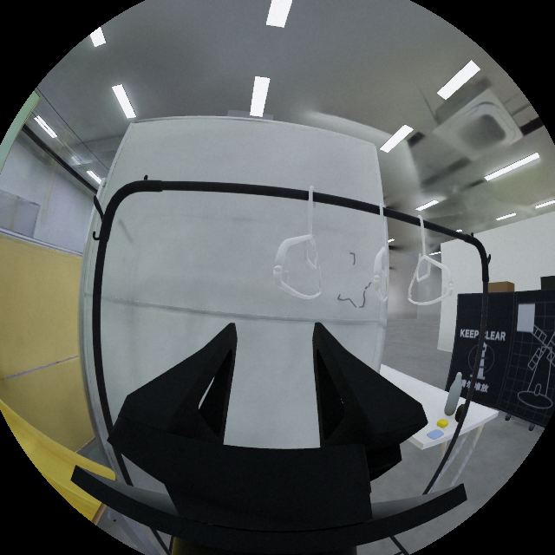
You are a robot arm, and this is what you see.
The end effector points straight at the point at (388, 212) after shifting 22.6 cm right and 0.7 cm up.
The end effector points straight at the white plastic clothes hanger at (277, 278) after shifting 0.1 cm right and 0.0 cm up.
The end effector points straight at the black clothes rack at (224, 186) after shifting 9.8 cm left and 5.0 cm up.
